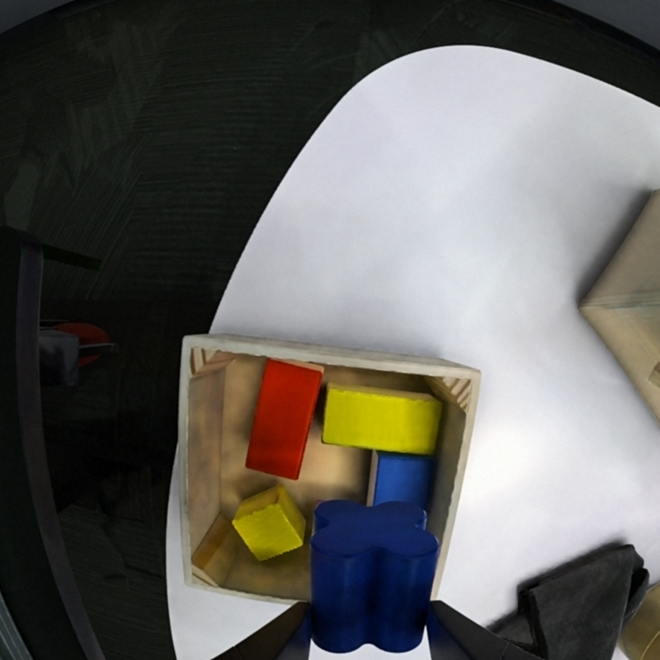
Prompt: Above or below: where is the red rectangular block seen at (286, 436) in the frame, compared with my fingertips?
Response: above

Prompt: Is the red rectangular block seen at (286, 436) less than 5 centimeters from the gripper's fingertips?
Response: no

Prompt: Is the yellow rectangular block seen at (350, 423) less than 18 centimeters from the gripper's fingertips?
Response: yes

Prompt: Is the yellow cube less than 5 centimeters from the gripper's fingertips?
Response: no

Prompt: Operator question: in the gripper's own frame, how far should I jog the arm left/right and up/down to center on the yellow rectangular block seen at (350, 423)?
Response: 1.0 centimeters left and 3.6 centimeters up

